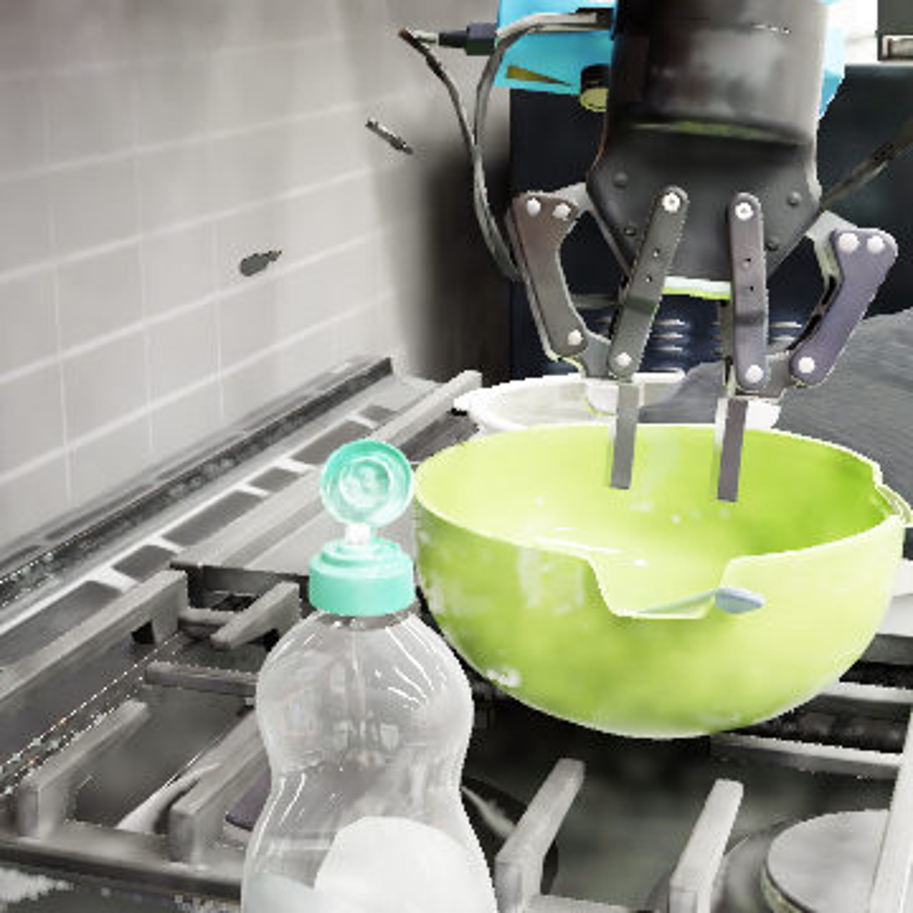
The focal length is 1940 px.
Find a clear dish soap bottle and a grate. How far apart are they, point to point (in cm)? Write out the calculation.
Clear dish soap bottle: at (338, 784), depth ≈ 53.9 cm
Grate: at (46, 807), depth ≈ 67.9 cm
Offset across the image ≈ 10.9 cm
Depth offset = 67.9 - 53.9 = 14.0 cm
Straight-line distance = √(offset across the image² + depth offset²) = √(10.9² + 14.0²) = 17.7 cm
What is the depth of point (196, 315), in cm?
113.6
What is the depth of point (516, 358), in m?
1.46
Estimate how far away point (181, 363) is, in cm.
112.1
